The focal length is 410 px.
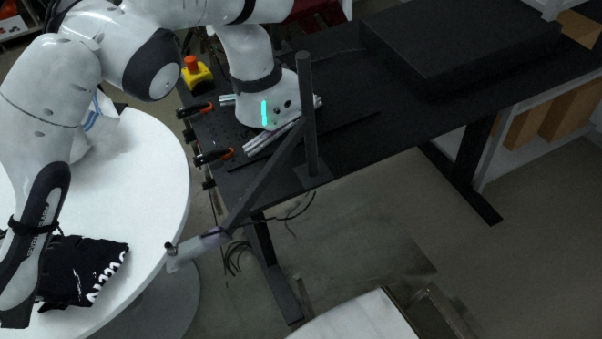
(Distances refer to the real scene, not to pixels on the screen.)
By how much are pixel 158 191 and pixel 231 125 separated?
0.960 ft

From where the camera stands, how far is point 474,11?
1298 mm

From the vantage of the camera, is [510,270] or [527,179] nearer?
[510,270]

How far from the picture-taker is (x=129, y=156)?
130.4cm

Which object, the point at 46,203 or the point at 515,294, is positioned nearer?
the point at 46,203

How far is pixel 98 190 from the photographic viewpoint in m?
1.23

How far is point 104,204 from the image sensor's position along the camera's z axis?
1.19m

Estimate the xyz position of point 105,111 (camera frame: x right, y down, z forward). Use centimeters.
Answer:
(-58.9, -17.4, 124.9)

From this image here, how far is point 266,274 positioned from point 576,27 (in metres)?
1.51

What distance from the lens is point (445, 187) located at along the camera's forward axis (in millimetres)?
1981

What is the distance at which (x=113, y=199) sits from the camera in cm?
119.9

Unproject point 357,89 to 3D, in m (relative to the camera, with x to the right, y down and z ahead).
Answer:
(0.166, -0.234, 1.223)

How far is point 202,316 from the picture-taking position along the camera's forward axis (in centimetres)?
167.5

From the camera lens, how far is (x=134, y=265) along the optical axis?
3.465 ft

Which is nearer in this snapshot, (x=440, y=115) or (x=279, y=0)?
(x=279, y=0)

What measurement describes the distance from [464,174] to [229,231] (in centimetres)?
139.2

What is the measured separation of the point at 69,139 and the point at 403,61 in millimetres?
889
